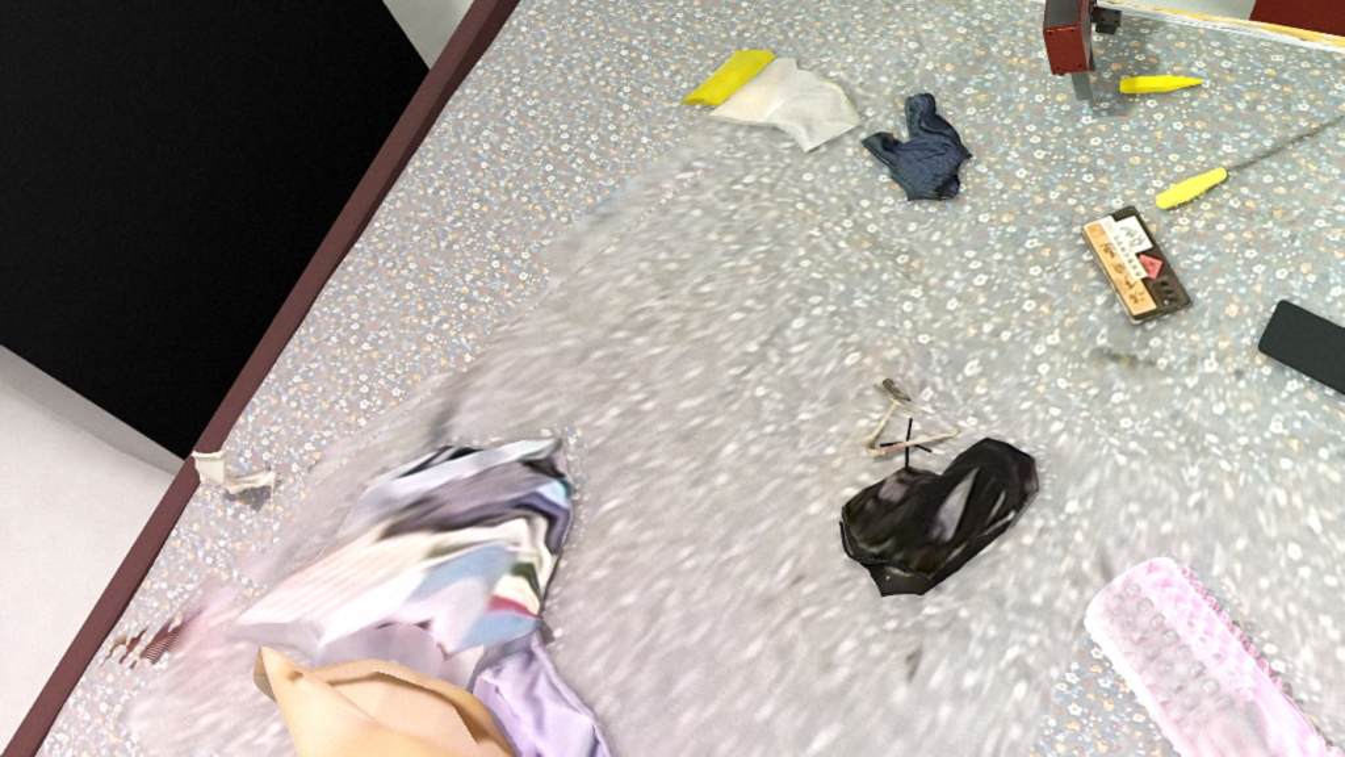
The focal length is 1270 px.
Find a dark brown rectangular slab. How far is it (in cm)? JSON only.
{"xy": [1146, 263], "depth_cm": 155.9}
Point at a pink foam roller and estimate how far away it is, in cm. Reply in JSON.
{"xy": [1172, 682], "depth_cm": 123.9}
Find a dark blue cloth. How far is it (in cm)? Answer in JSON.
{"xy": [930, 176], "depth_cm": 170.2}
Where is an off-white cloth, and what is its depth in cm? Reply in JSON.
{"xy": [809, 124], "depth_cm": 178.5}
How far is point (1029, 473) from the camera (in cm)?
148.0
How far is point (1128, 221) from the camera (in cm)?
159.1
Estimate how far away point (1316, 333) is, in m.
1.463
